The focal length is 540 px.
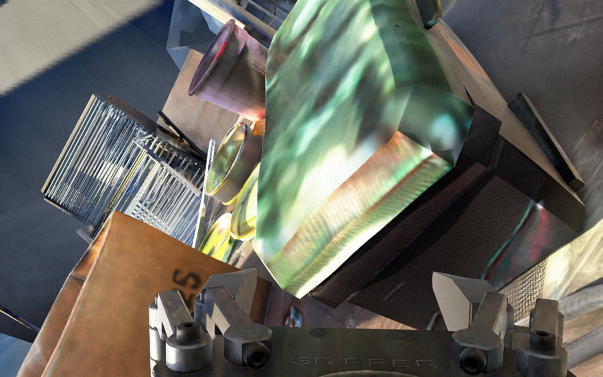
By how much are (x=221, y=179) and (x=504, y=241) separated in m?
0.688

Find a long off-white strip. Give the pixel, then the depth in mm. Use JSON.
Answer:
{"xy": [196, 237], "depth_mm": 909}

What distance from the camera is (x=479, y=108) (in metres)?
0.253

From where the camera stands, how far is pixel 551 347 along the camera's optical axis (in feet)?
0.372

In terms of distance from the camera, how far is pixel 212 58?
0.799m

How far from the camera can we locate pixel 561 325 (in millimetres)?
153

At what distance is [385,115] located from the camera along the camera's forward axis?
0.249m

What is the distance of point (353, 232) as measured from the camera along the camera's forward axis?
27.1 centimetres

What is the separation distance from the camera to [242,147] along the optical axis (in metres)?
0.822

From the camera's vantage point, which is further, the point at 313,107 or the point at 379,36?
the point at 313,107

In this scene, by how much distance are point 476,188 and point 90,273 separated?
35.9 centimetres

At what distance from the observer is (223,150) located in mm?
934

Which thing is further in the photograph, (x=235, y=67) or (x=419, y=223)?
(x=235, y=67)

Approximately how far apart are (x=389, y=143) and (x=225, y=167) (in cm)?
71.7

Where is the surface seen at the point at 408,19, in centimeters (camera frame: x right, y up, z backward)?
(6.3, 9.9, -31.5)

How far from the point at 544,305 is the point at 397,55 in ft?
0.545

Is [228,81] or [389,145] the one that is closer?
[389,145]

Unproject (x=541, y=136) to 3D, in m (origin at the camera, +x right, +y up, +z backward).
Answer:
(0.150, 0.032, -0.335)
